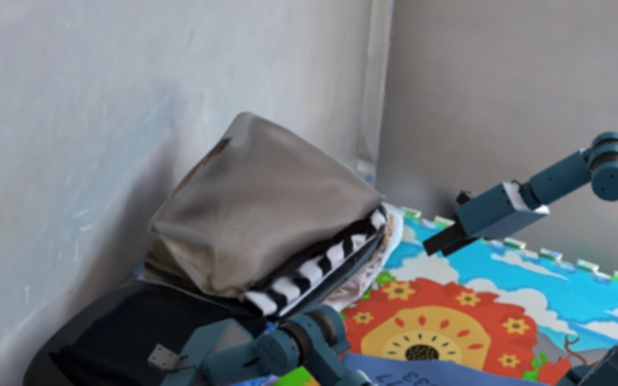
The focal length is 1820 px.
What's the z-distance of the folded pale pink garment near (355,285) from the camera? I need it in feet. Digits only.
9.6
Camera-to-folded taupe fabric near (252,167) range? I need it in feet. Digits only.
9.5
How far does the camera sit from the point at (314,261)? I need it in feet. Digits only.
9.3
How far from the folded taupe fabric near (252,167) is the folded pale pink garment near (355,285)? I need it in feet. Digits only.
0.8
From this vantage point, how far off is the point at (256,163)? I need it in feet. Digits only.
9.6
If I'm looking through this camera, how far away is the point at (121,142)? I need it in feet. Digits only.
9.2
